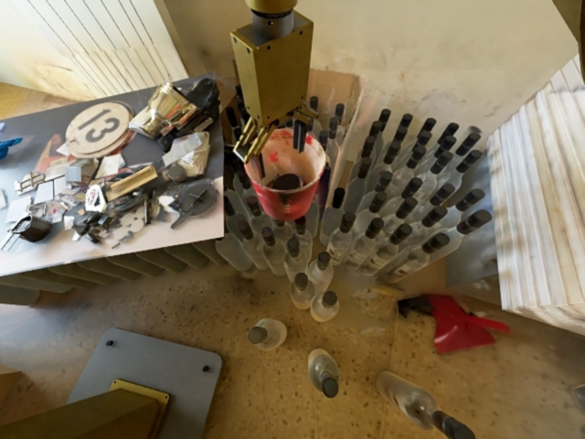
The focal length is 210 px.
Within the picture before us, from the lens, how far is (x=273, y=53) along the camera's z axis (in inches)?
8.55

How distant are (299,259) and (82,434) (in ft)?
1.856

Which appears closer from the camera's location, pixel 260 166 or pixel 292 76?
pixel 292 76

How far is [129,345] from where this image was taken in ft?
2.291

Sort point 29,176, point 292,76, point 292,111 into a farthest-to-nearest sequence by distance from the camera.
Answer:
point 29,176 → point 292,111 → point 292,76

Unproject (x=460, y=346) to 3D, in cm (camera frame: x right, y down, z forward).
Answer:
(53.0, 40.0, 65.0)

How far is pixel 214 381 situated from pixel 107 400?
26.8 cm

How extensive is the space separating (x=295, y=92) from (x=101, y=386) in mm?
996

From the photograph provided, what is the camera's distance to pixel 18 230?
0.485 meters

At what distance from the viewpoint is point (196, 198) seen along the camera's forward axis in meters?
0.517

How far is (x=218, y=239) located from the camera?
1.947 feet

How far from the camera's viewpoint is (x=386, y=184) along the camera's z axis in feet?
1.897

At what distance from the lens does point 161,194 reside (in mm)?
542

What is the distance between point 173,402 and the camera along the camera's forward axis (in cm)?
61.9

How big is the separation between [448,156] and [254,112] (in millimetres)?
594

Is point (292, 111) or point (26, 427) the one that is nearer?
point (292, 111)

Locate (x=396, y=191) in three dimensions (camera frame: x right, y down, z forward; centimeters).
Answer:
(37.7, -10.1, 74.8)
